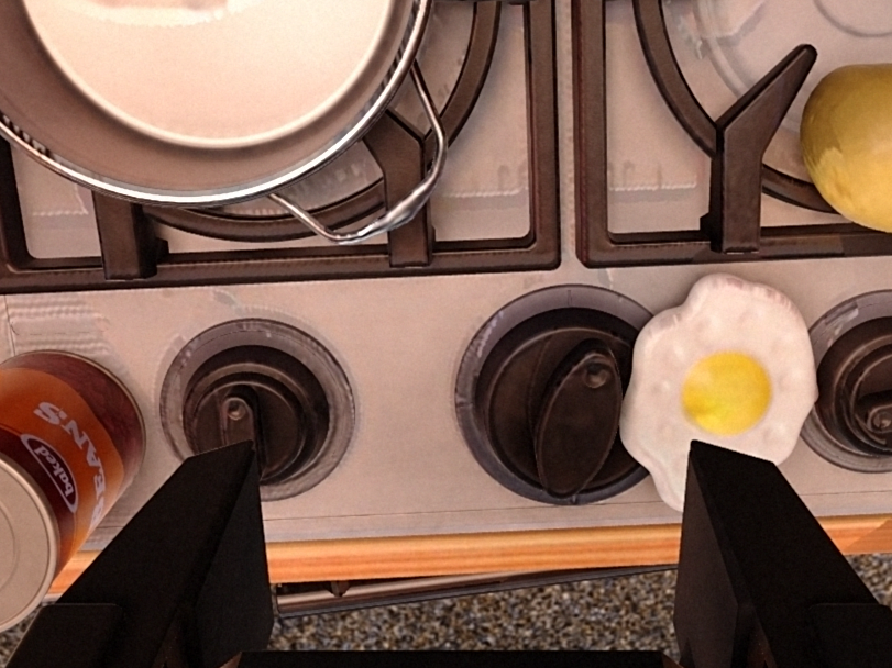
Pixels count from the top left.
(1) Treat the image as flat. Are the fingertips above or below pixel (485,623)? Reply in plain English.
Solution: In the image, the fingertips are above pixel (485,623).
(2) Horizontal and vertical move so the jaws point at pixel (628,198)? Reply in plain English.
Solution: Before approaching pixel (628,198), the arm must first move 3.5 cm to the right and 0.6 cm up.
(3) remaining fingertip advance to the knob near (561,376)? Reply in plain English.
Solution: The along-axis distance from the fingertips to the knob near (561,376) works out to 10.4 cm.
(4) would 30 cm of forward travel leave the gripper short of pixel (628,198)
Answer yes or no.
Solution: no
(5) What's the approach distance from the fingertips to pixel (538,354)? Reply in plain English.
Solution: Ignoring sideways offset, pixel (538,354) is ahead of the fingertips along the gripper's pointing direction by 11.3 cm.
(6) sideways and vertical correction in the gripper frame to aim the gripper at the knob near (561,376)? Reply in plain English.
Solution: In the gripper's frame, pointing the fingers straight at the knob near (561,376) calls for a shift of 1.9 cm to the right and 2.9 cm down.
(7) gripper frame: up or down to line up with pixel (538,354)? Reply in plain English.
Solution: In the gripper frame, pointing straight at pixel (538,354) requires the gripper to move down.
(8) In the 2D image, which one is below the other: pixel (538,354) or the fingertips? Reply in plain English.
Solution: The fingertips appear below pixel (538,354) in the 2D image.
